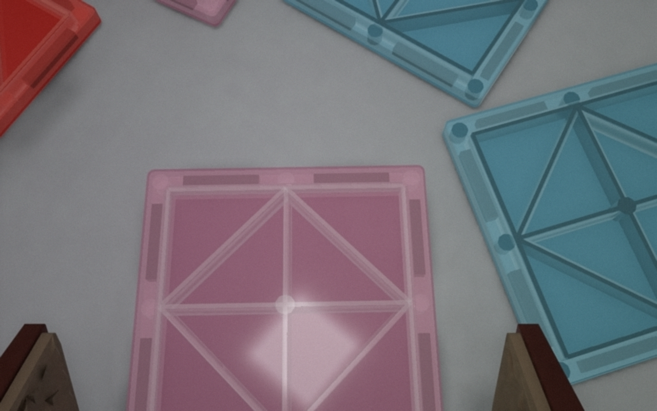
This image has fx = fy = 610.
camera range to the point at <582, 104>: 0.17m.
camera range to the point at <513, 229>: 0.16m.
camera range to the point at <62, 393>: 0.10m.
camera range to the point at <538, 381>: 0.09m.
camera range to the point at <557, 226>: 0.16m.
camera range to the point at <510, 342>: 0.10m.
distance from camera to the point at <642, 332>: 0.15m.
